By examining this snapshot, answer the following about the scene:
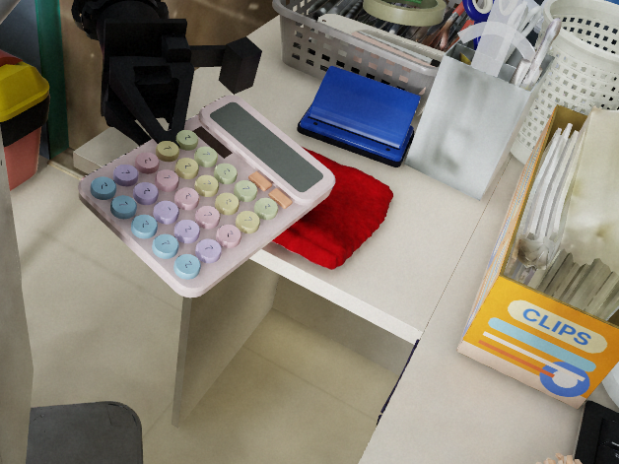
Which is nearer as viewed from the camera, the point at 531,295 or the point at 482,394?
the point at 531,295

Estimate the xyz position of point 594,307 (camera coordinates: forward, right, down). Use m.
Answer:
(0.477, 0.202, 0.054)

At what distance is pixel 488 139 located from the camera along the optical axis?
631 millimetres

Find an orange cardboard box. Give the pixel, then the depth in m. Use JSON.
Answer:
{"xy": [502, 307], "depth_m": 0.481}

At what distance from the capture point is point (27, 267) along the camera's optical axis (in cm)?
143.6

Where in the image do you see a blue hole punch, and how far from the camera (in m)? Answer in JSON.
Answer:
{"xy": [342, 94], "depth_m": 0.701}

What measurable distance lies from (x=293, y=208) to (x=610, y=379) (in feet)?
0.911

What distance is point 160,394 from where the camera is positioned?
1280 millimetres

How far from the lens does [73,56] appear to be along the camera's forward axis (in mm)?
1537

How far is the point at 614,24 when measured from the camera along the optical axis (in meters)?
0.712

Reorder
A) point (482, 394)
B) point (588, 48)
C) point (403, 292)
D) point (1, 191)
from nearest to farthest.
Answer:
point (1, 191) < point (482, 394) < point (403, 292) < point (588, 48)

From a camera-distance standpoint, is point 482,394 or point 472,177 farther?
point 472,177

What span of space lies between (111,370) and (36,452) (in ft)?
1.285

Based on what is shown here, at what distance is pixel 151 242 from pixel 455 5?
0.794 metres

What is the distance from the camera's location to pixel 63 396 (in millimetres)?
1239

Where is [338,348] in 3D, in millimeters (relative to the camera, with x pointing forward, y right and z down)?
(1440, 62, 250)

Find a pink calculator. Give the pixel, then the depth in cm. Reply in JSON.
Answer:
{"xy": [237, 177], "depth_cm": 51.4}

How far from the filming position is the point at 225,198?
49.2 cm

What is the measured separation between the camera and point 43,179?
1639 mm

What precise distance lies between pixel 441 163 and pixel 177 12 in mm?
853
